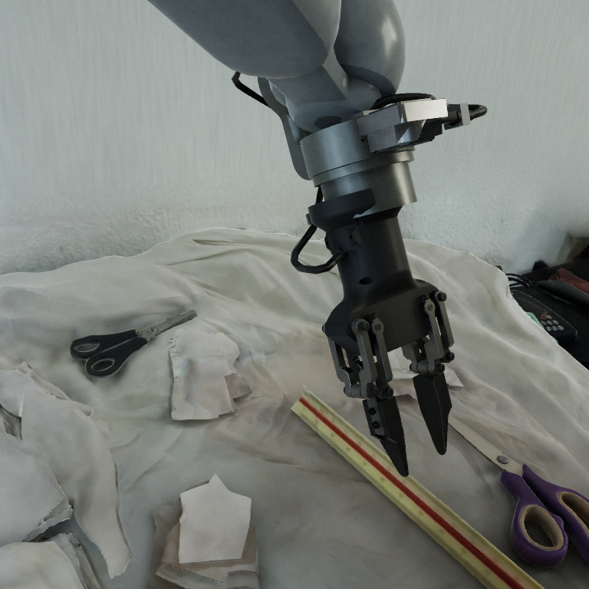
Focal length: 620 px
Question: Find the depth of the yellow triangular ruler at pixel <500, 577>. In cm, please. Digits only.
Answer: 40.7

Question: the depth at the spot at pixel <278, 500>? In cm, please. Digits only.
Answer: 46.3

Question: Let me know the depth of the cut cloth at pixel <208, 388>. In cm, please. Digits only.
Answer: 55.6

